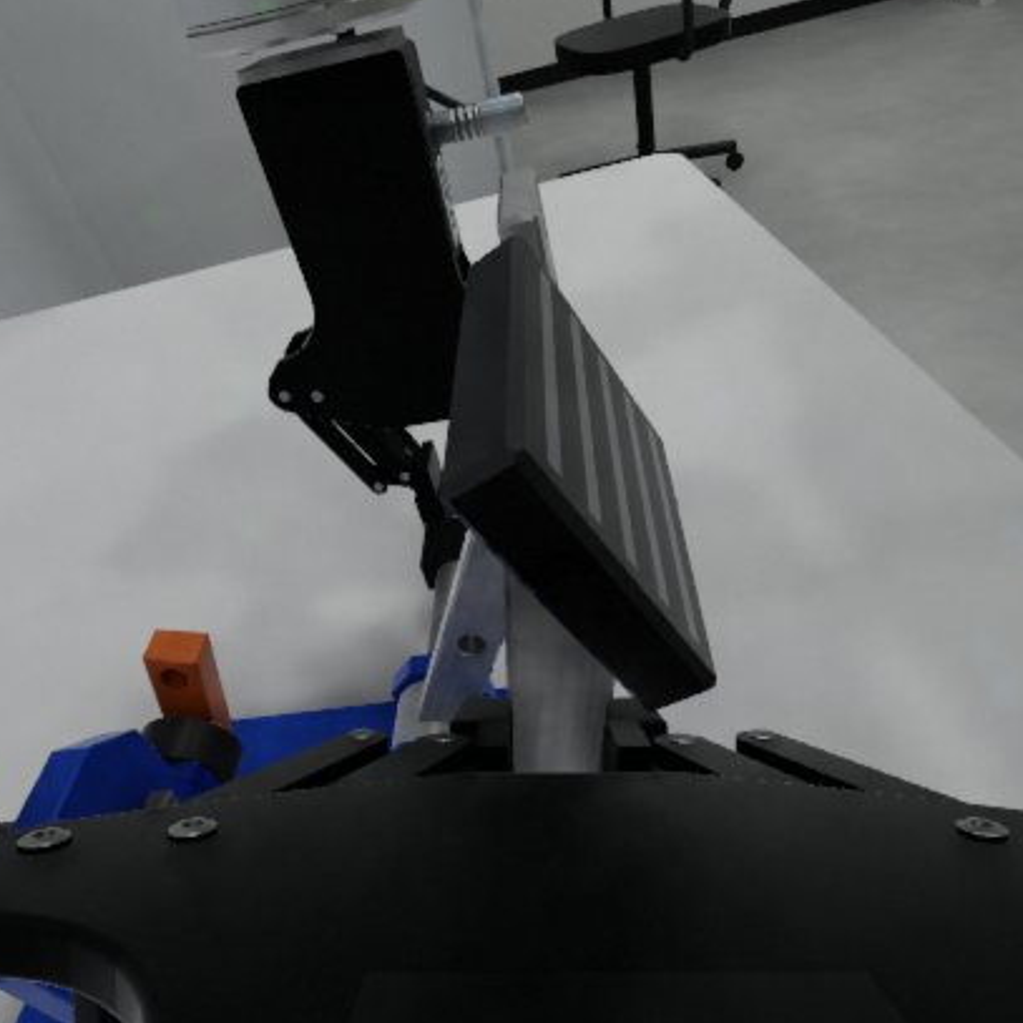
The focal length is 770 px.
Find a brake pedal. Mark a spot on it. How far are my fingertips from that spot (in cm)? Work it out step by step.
Where the fingertips would meet: pixel (553, 745), depth ≈ 12.6 cm
Brake pedal: pixel (609, 617), depth ≈ 6.6 cm
Ahead = object depth − fingertip depth = 6.6 − 12.6 = -6.0 cm
Right of the fingertips ≈ 0.2 cm
Down from the fingertips ≈ -2.3 cm
Total distance = √(ahead² + right² + down²) = √((-6.0)² + 0.2² + (-2.3)²) = 6.4 cm
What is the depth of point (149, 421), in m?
0.45
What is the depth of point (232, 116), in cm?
76.1
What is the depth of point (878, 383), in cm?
33.7
